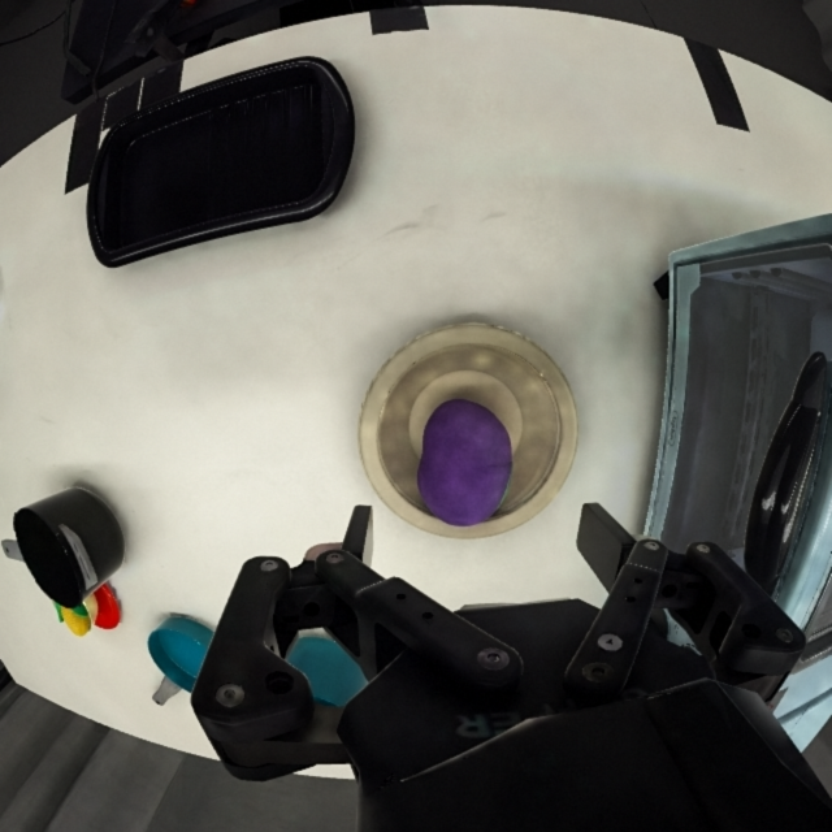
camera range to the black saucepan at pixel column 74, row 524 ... 11in
